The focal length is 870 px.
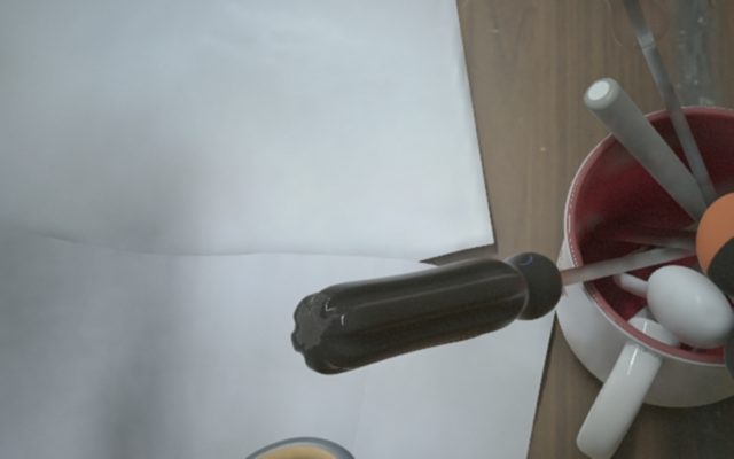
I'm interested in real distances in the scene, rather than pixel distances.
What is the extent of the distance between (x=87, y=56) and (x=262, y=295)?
178mm

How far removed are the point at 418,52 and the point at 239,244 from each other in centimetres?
13.2

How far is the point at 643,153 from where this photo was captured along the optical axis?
0.30 metres

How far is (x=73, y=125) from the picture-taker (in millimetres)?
449

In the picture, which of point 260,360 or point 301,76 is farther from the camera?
point 301,76

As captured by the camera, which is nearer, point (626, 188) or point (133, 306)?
point (626, 188)

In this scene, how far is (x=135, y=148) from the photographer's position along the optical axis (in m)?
0.44

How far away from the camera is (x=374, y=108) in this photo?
428 mm

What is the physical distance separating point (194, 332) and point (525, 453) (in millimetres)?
155

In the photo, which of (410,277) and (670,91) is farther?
(670,91)

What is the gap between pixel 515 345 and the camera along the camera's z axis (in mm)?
369

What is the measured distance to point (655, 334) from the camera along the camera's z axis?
0.942ft

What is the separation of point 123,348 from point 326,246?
0.340 feet

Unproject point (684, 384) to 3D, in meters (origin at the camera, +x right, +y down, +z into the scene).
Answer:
(0.114, 0.056, 0.313)

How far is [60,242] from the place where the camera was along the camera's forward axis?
1.364 ft

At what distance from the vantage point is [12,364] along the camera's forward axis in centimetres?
39.4

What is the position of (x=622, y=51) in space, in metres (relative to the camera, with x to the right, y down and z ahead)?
(0.125, -0.087, 0.426)
